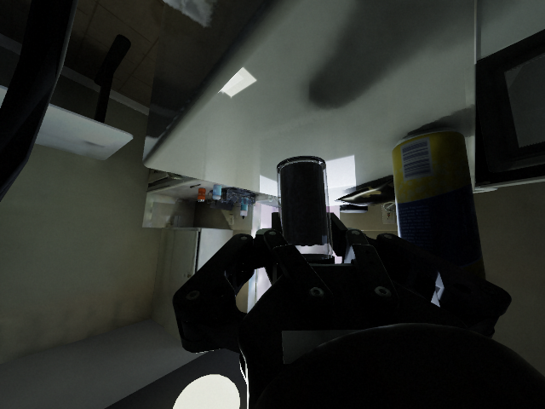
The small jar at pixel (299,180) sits 14 cm from the camera.
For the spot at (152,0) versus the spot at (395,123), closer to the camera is the spot at (395,123).
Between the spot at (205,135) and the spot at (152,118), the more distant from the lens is the spot at (152,118).
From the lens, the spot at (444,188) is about 16 cm away.
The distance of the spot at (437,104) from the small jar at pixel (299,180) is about 12 cm.
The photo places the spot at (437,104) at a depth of 14 cm.
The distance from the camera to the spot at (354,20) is 9 cm.
